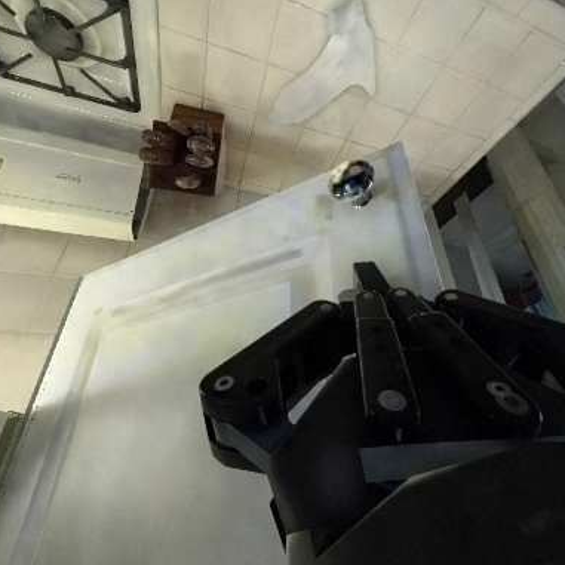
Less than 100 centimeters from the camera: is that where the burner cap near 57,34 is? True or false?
true
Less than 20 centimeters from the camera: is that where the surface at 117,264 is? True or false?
false
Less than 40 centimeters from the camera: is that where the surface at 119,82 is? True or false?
false
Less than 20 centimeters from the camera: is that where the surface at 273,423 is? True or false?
true
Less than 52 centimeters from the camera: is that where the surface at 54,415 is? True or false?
true
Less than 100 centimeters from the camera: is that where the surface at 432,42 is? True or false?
true
